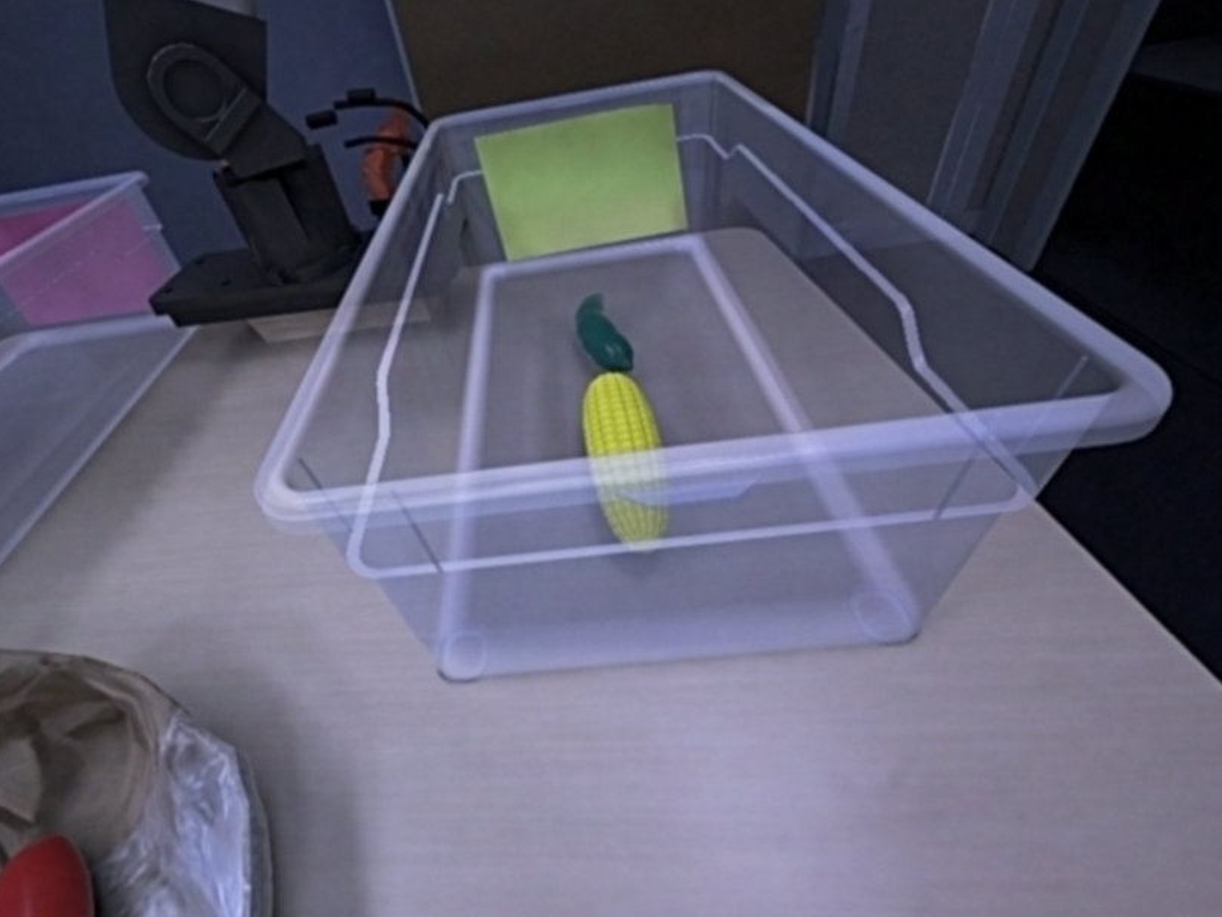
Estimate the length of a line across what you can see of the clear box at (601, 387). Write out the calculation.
Physical size ≈ 22.0 cm
Edge pixels: (374, 235), (932, 610)
Apparent size = √((932 − 374)² + (610 − 235)²) = 672 px
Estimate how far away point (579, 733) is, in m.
0.167
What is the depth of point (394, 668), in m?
0.191
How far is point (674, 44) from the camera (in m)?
1.221
